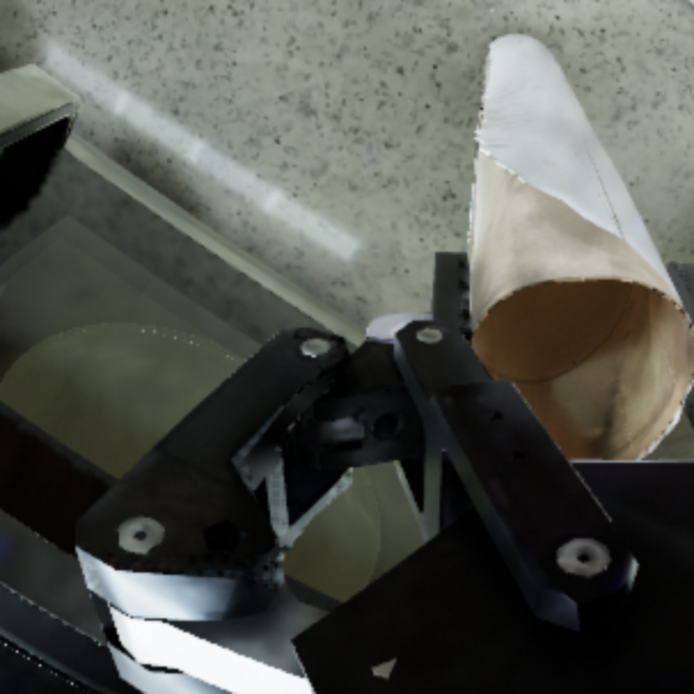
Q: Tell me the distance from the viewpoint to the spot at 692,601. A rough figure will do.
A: Somewhere near 7 cm.
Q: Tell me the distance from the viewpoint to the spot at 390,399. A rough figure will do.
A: Somewhere near 12 cm.
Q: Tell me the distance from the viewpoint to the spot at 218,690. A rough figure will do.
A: Somewhere near 9 cm.
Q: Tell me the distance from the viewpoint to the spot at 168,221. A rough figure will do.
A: Somewhere near 38 cm.
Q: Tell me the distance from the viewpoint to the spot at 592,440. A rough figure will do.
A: Somewhere near 16 cm.
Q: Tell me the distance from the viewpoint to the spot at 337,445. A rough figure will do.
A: Somewhere near 12 cm.
